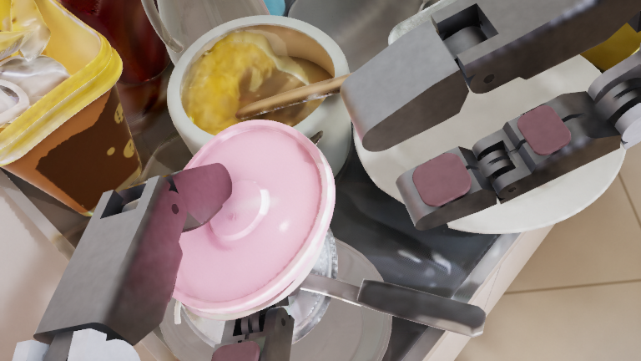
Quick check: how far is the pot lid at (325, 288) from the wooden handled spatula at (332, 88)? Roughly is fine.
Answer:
Approximately 17 centimetres
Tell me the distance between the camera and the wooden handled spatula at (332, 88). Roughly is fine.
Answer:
Approximately 45 centimetres
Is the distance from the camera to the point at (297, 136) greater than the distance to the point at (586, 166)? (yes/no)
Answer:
No
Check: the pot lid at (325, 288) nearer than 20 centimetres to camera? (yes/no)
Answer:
No
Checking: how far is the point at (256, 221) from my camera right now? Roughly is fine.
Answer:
Approximately 28 centimetres
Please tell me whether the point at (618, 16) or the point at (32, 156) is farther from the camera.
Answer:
The point at (32, 156)
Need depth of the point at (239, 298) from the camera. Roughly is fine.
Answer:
Approximately 27 centimetres
